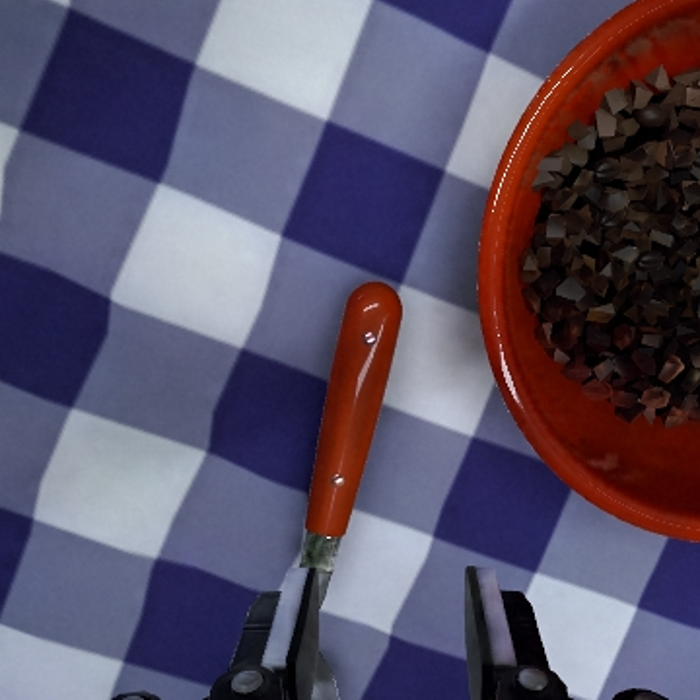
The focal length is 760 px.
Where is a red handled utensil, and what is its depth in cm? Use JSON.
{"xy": [352, 409], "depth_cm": 25.2}
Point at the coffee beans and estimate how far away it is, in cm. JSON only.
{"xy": [652, 364], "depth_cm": 25.1}
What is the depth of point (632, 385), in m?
0.260
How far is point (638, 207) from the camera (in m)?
0.242
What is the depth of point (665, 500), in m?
0.228
